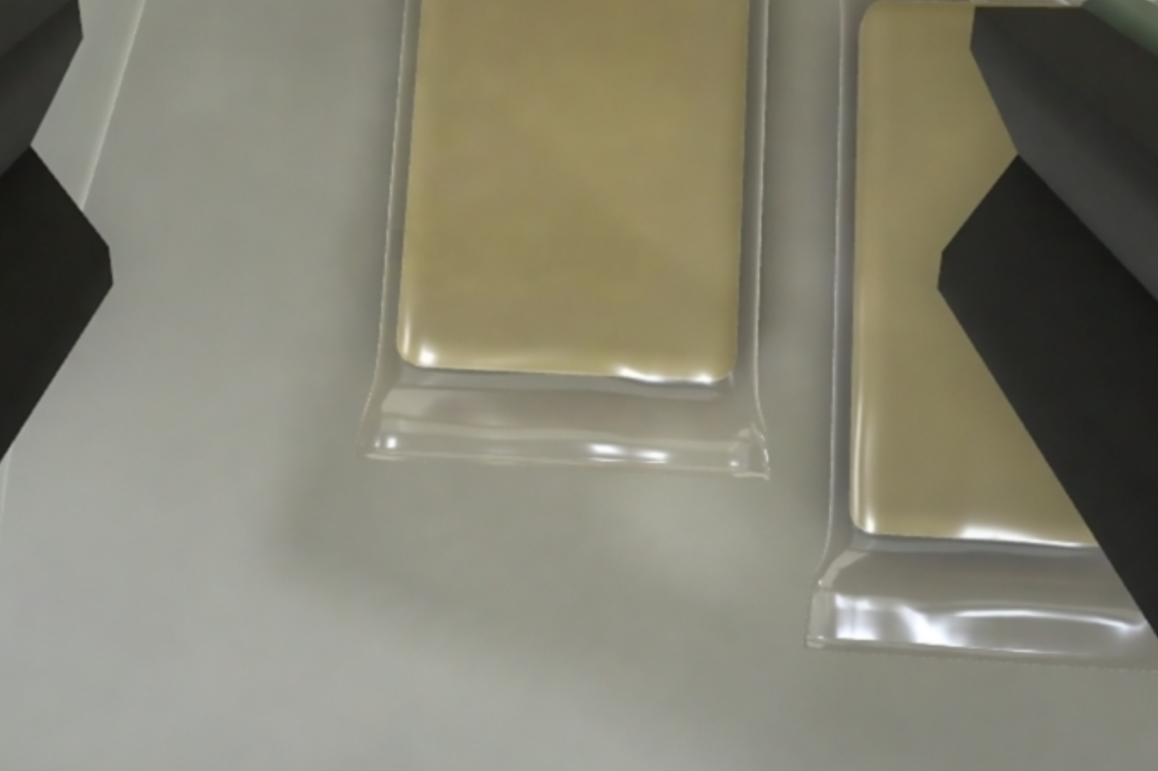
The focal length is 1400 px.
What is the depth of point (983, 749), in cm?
13.5
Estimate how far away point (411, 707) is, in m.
0.139
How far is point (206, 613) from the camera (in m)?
0.142
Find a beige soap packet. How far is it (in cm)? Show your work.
Pixel: (545, 257)
Edge pixels: (400, 64), (766, 83)
Size in pixels = sqrt((766 - 400)**2 + (83 - 64)**2) = 366 px
Real size ~ 3.7 cm
Distance from the camera = focal length * real size / size in pixels = 1400 * 3.7 / 366 = 14.2 cm
